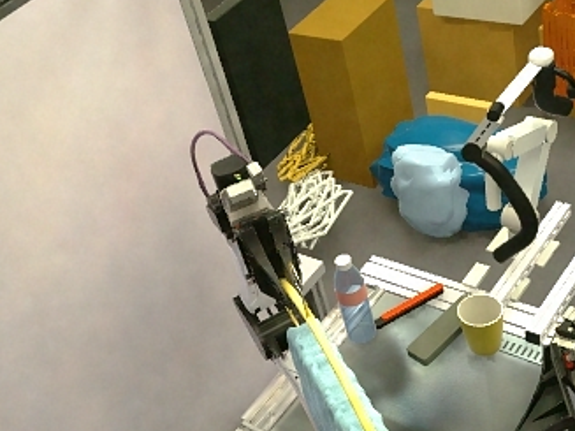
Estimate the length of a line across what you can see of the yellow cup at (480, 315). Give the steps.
Real size ≈ 11.5 cm
Endpoints: (480, 294), (480, 354)
Size in the image = 354 - 294 = 60 px
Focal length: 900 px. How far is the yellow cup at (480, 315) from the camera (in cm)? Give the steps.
Depth = focal length · real size / size in the image = 900 · 11.5 / 60 = 172.5 cm
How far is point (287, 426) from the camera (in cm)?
171.9
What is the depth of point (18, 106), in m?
1.223
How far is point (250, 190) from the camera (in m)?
1.169
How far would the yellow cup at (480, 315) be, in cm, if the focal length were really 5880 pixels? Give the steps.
Depth = focal length · real size / size in the image = 5880 · 11.5 / 60 = 1127.0 cm
